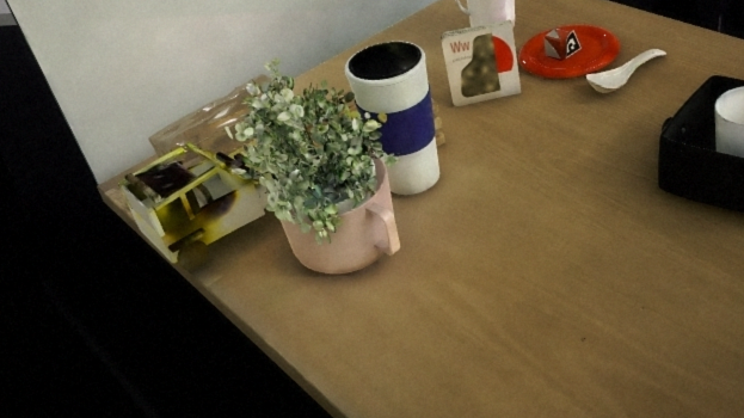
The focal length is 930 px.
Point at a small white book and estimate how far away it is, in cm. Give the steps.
Position in the image: (481, 74)
Edges: (446, 70), (516, 56)
Size in the image = sqrt((516 - 446)^2 + (70 - 56)^2) = 71 px
Real size: about 9.0 cm
Depth = focal length * real size / size in the image = 930 * 9.0 / 71 = 117.9 cm
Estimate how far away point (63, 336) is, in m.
2.135
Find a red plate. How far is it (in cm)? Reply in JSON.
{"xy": [594, 56], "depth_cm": 124.9}
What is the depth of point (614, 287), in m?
0.909
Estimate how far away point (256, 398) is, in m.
1.865
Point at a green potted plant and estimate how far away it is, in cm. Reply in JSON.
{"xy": [334, 174], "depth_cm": 96.9}
